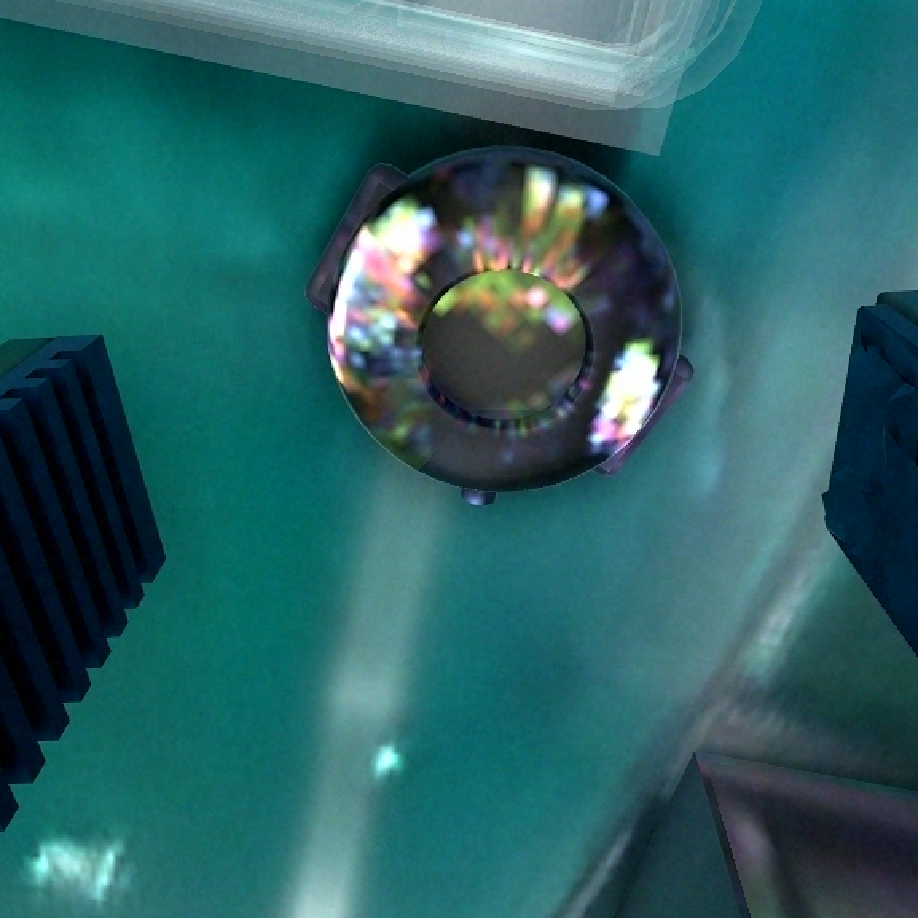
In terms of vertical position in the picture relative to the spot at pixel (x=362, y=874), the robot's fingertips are further up.
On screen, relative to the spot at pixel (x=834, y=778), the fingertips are higher.
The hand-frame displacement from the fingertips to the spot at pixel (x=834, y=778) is 6.5cm to the right, 8.7cm down and 3.7cm forward.
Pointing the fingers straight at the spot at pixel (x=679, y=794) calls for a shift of 3.7cm to the right and 9.0cm down.
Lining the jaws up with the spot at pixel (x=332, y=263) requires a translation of 1.8cm to the left and 0.8cm up.
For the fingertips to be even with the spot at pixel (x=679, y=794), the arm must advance 3.5cm.
